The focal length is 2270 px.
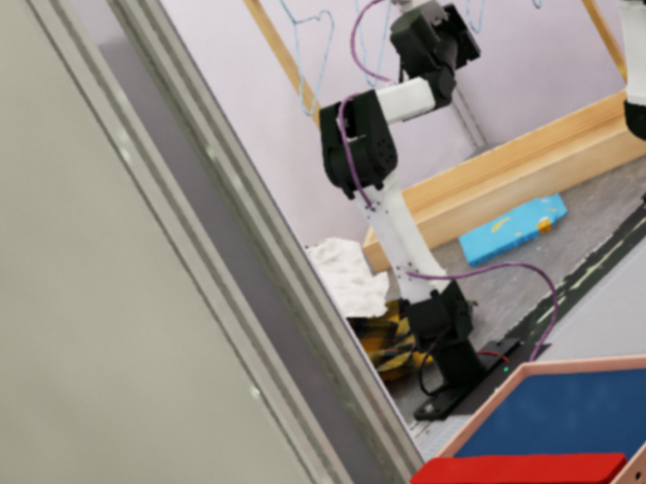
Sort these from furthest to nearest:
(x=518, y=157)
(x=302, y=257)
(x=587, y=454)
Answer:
(x=518, y=157), (x=302, y=257), (x=587, y=454)

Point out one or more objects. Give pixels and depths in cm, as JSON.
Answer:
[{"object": "blue folded cloth", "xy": [527, 215], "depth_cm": 392.5}, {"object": "red block", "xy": [517, 477], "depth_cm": 273.2}]

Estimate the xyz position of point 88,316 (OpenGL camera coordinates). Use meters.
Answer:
(-0.320, -0.102, -3.088)

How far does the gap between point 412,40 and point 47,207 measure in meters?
0.779

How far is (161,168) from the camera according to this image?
8.987 feet

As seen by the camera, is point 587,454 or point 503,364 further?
point 503,364

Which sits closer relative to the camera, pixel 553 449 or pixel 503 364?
pixel 553 449

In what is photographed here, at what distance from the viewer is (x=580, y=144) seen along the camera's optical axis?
4.146 m

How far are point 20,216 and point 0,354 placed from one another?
0.344 meters

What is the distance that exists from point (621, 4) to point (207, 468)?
1.061m

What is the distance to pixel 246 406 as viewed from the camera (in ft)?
9.667

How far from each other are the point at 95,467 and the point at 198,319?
51.8 cm

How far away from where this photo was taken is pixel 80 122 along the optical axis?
2.820m

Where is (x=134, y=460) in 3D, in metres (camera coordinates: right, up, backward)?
(-0.269, -0.313, -3.237)

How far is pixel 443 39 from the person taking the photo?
3.627m

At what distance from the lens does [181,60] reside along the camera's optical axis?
2824 millimetres

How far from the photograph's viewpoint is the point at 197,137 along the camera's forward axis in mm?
2861

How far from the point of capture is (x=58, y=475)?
3.429 m
